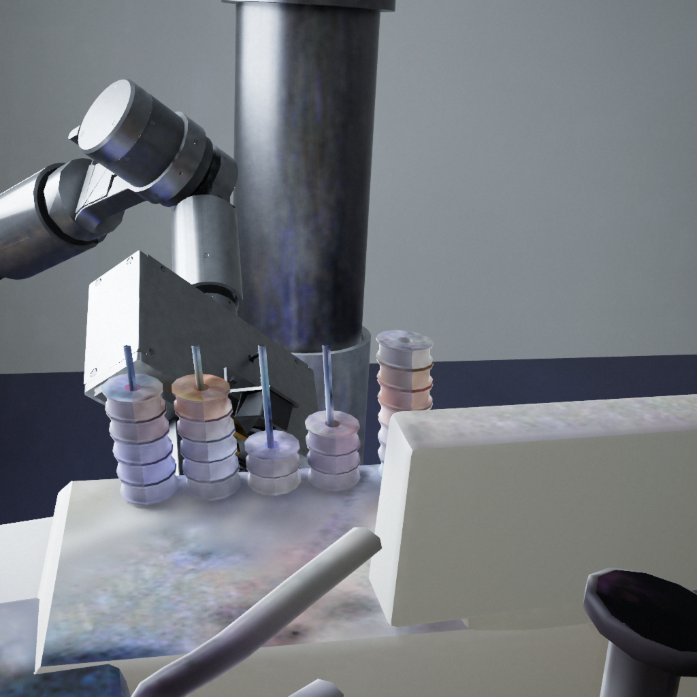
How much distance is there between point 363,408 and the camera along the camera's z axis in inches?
40.44

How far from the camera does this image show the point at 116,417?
1.179 ft

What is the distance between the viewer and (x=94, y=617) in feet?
1.023

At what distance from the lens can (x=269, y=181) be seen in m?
0.916

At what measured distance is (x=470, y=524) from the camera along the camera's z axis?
294mm

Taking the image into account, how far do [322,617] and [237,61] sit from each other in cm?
70.8

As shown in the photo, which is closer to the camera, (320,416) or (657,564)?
(657,564)

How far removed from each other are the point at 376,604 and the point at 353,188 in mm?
653

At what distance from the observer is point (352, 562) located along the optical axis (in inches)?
10.04

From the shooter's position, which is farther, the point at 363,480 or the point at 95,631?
the point at 363,480

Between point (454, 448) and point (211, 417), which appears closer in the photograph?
point (454, 448)

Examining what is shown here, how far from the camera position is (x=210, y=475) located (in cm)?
37.6

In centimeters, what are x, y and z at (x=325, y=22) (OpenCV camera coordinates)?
(-2.1, -29.4, 86.9)

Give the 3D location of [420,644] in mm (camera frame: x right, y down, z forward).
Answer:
(23, 96, 314)

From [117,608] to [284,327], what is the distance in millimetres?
646

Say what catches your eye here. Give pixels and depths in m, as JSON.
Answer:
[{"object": "lavender ribbed column", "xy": [190, 468], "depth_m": 0.377}]

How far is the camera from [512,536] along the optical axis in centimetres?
30.1

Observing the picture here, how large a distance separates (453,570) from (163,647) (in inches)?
3.68
